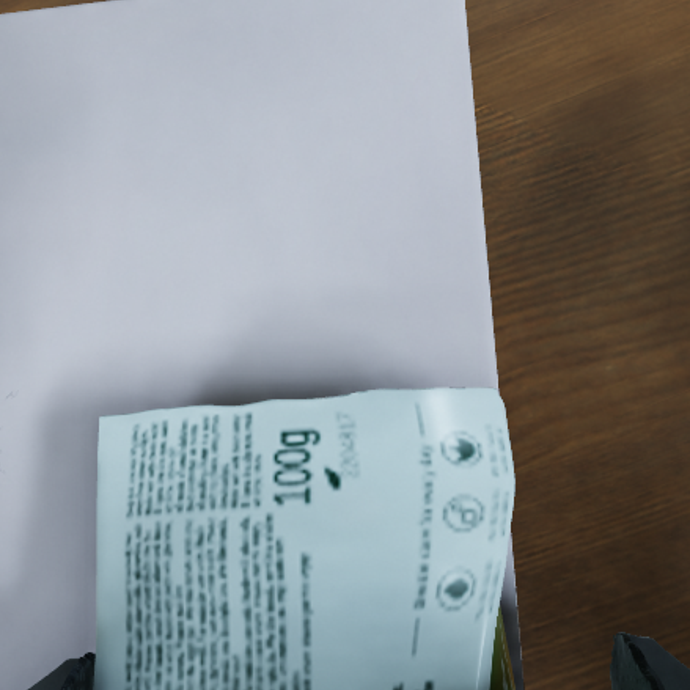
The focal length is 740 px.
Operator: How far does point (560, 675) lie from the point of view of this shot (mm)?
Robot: Roughly 190 mm
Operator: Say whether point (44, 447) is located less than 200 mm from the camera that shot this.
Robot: Yes
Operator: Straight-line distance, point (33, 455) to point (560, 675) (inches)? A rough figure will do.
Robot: Roughly 6 in
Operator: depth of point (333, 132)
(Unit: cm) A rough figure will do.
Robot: Roughly 14 cm
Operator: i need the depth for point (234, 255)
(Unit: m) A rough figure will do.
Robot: Roughly 0.14 m
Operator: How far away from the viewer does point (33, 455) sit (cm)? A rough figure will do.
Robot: Roughly 13 cm
